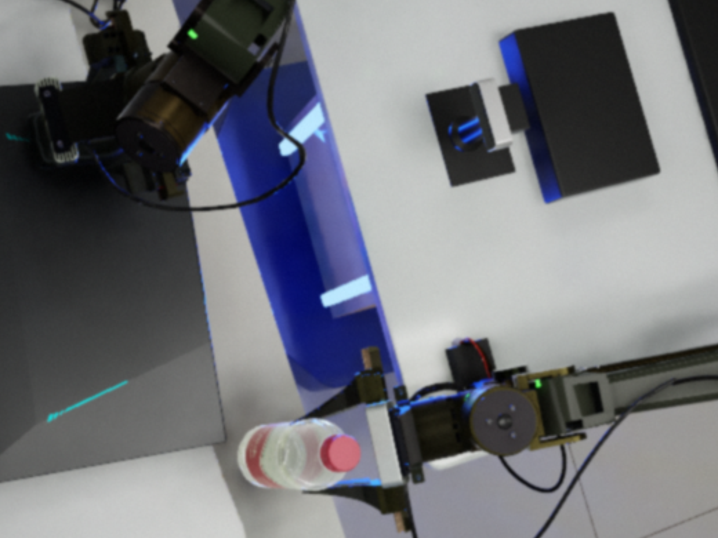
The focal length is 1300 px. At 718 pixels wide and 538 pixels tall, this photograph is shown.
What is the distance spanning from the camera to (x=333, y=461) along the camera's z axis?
3.667 ft

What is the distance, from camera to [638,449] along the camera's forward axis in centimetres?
236.6

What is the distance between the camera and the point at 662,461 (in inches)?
93.72

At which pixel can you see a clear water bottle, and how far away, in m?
(283, 464), 1.177 m

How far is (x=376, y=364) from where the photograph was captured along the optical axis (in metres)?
1.212

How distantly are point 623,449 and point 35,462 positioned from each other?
4.677 feet

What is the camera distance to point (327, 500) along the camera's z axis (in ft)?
4.428

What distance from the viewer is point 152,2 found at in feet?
4.461

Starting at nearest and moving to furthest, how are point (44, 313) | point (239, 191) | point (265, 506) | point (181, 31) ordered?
point (181, 31) < point (44, 313) < point (265, 506) < point (239, 191)

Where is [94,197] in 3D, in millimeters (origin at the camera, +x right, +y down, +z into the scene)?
(-248, -67, 1219)

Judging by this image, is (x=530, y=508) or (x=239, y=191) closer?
(x=239, y=191)

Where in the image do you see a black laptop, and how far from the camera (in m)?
(134, 345), 1.213 m

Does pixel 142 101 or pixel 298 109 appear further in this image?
pixel 298 109

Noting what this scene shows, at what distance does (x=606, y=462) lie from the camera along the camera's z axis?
233.8 cm

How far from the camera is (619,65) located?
5.004ft

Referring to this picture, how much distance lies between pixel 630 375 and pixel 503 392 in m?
0.146

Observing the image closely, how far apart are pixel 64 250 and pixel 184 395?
17.6cm

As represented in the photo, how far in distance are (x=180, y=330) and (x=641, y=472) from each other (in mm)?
1352

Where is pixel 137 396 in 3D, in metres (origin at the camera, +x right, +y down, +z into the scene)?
(-0.206, 0.119, 1.207)
